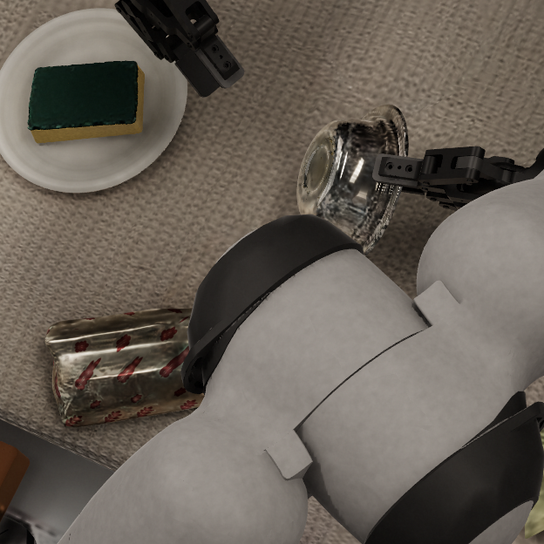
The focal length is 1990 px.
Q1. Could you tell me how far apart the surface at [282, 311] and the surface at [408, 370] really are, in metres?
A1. 0.07 meters

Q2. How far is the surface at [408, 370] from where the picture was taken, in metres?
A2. 1.02 meters

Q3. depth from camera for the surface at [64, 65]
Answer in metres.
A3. 1.74 meters

